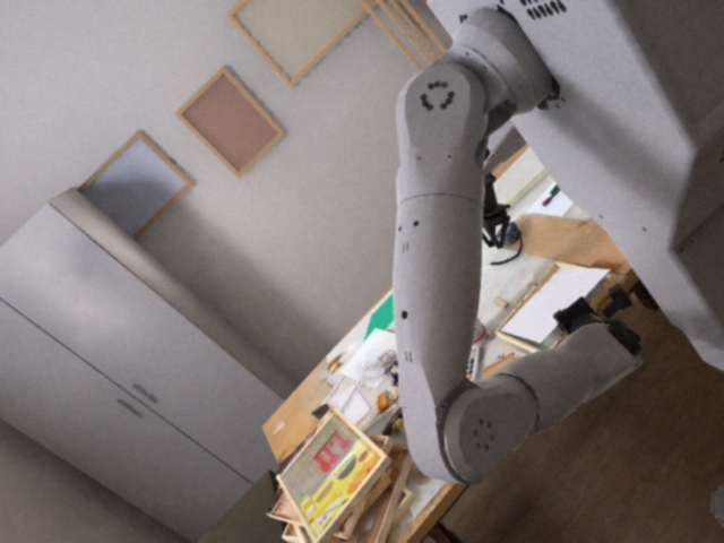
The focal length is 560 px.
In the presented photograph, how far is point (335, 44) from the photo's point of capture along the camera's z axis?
2.842 meters

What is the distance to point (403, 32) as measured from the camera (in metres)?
2.794

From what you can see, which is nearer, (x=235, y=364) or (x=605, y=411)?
(x=605, y=411)

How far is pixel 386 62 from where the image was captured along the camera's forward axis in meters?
2.950

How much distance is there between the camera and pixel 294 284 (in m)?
3.174

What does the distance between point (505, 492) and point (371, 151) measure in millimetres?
1830

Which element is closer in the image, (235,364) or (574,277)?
(574,277)

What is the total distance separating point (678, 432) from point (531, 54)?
1.623 meters

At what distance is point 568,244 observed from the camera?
141.1 centimetres

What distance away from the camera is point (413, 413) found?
0.677 metres

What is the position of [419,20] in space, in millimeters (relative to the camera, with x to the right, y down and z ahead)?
(284, -1246, 2787)

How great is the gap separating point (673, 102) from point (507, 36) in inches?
8.74

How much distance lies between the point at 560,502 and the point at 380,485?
1.085m

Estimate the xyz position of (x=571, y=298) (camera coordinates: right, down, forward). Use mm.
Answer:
(453, 57, 1209)

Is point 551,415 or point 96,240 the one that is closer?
point 551,415

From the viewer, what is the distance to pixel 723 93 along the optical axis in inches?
23.69

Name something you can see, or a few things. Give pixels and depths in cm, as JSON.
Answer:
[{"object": "blue tape measure", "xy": [513, 230], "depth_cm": 157.5}, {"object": "white rectangular sheet", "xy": [574, 279], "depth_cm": 126.4}, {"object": "green folder", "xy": [385, 318], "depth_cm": 180.5}, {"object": "white card", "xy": [355, 411], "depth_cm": 154.2}]

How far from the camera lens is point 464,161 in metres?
0.707
